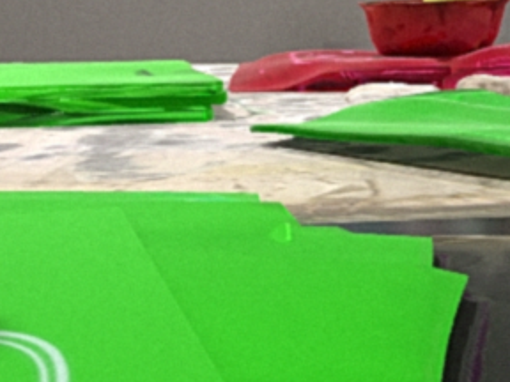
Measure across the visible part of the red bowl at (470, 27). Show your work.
True span ≈ 18.2 cm
Edge pixels: (368, 29), (499, 26)
Apparent span = √((499 − 368)² + (29 − 26)²) = 131 px
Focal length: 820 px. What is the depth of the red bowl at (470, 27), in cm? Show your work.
Depth = focal length × true span / apparent span = 820 × 18.2 / 131 = 113.9 cm
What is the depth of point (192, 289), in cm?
31.1
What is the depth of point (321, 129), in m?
0.594
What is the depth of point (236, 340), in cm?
27.0
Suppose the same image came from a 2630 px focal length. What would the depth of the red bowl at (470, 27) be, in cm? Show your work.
Depth = focal length × true span / apparent span = 2630 × 18.2 / 131 = 365.4 cm
